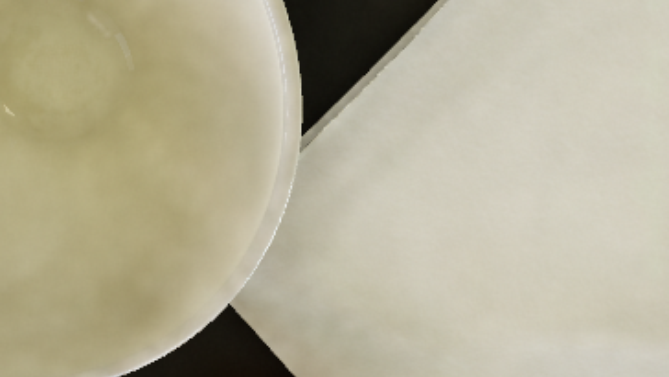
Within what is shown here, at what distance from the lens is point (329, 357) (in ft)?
0.825

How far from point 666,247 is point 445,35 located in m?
0.081

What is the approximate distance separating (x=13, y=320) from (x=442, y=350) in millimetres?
111

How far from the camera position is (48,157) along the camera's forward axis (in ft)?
0.742

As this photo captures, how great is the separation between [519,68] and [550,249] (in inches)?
1.87

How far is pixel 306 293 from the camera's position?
9.57 inches

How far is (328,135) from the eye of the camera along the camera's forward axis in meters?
0.233

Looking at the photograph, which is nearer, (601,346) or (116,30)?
(116,30)

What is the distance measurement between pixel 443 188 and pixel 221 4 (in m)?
0.078

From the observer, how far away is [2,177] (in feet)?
0.723

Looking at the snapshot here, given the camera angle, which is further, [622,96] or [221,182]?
[622,96]

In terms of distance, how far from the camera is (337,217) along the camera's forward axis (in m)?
0.240

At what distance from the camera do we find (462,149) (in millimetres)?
239

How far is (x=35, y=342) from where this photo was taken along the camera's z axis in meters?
0.195

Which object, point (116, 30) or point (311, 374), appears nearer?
point (116, 30)

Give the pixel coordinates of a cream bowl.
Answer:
[85,192]

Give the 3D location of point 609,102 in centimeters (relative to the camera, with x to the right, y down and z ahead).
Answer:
(6.7, -2.1, 23.9)

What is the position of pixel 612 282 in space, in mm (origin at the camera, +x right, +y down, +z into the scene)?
(72, 25, 250)
